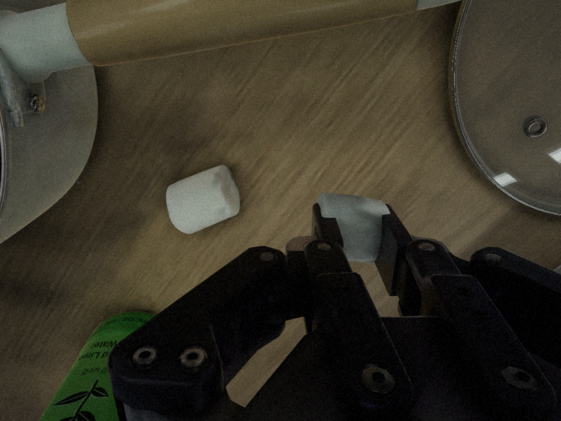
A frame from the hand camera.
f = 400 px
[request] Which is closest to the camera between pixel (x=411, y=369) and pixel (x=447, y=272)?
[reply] Pixel (x=411, y=369)
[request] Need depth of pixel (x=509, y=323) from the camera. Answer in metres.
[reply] 0.124 m
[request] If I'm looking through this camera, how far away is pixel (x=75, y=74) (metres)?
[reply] 0.174 m
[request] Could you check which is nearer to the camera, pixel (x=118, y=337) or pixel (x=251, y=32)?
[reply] Pixel (x=251, y=32)
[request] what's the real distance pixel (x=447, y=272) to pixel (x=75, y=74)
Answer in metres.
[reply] 0.168 m
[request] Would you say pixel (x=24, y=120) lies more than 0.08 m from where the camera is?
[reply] Yes
